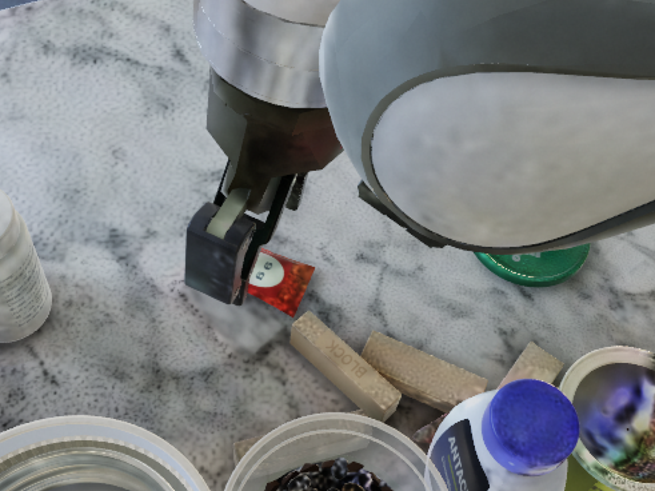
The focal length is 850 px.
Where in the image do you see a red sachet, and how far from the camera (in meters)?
(284, 276), 0.537 meters

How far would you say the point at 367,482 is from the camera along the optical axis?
38.3cm

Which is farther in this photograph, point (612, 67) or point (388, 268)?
point (388, 268)

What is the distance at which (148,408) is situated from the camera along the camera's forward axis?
0.489 m

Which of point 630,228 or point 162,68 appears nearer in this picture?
point 630,228

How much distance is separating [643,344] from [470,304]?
11.5 cm

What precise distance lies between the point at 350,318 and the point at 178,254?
0.388ft

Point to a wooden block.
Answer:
(318, 347)

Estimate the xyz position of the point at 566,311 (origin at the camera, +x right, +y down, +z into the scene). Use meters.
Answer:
(0.157, 0.043, 0.549)

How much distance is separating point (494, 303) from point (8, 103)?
0.364 m

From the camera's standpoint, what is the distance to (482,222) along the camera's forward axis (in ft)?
0.737

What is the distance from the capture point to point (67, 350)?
1.656 ft

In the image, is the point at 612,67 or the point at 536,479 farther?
the point at 536,479

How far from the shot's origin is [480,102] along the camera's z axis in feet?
0.649

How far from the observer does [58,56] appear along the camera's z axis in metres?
0.632

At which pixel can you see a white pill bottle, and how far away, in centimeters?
[12, 310], 47.7 centimeters

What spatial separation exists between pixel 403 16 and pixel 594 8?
0.044 m

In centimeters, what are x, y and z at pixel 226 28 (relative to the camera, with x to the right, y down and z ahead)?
(-3.9, -8.4, 33.0)

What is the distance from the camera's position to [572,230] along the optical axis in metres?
0.226

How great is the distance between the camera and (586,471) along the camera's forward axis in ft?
1.416
